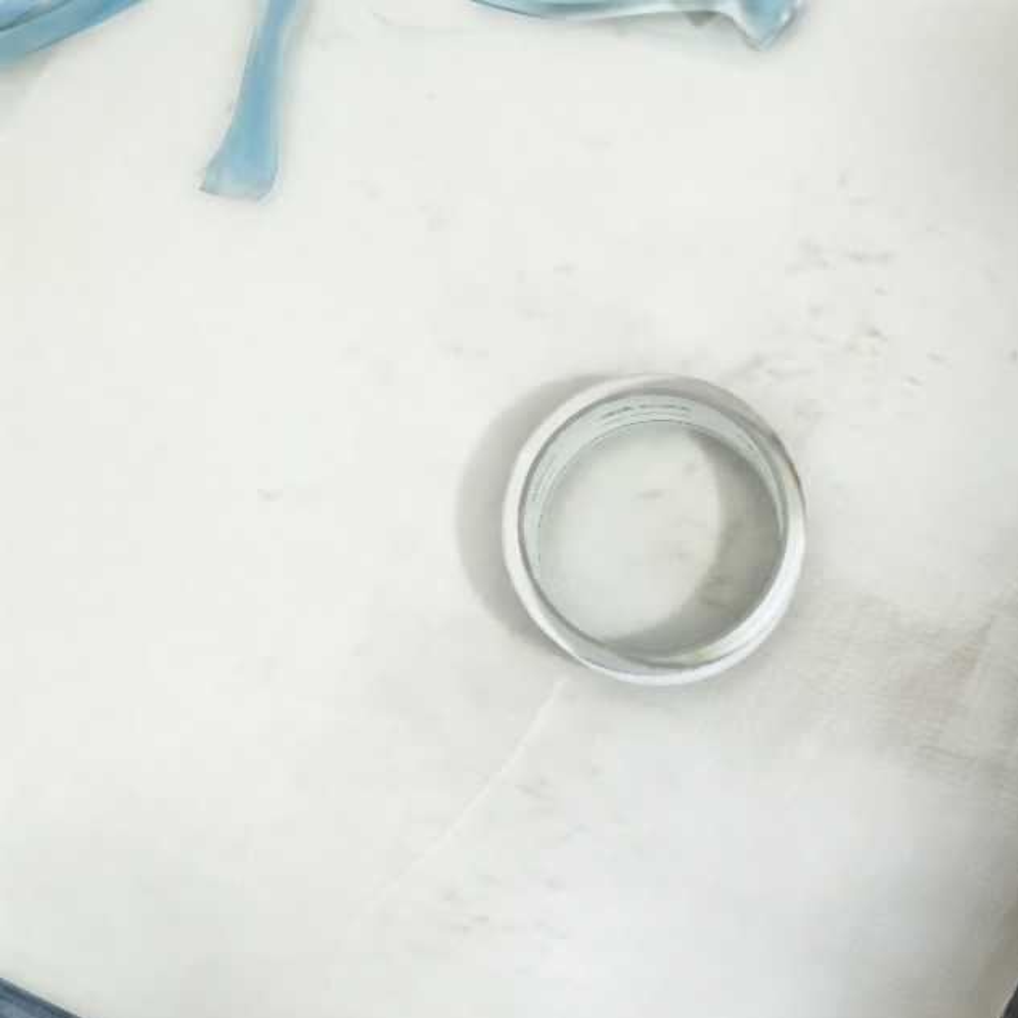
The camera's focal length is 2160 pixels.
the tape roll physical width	90 mm
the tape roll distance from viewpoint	651 mm
